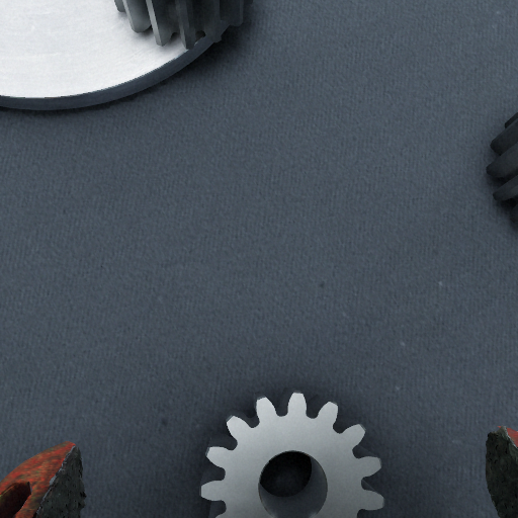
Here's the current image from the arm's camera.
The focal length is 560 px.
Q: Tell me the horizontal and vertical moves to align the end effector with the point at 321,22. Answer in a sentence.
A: That's 0.8 in to the right and 3.1 in up.
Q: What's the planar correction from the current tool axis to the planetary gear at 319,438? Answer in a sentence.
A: To center the planetary gear at 319,438 on the tool axis, the gripper moves 0.4 in to the right and 0.6 in down.
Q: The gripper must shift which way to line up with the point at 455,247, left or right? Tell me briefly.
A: Right, as far as I can tell.
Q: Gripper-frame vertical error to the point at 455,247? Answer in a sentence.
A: The gripper's vertical error to the point at 455,247, expressed in its own frame, is 0.6 in up.
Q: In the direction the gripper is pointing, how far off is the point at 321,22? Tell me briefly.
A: 4.5 in in the pointing direction.
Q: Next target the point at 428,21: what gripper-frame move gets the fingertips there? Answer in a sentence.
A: Shift 2.1 in to the right, 3.1 in up and 4.5 in forward.
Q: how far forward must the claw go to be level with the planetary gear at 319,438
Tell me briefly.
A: Approx. 1.2 in.
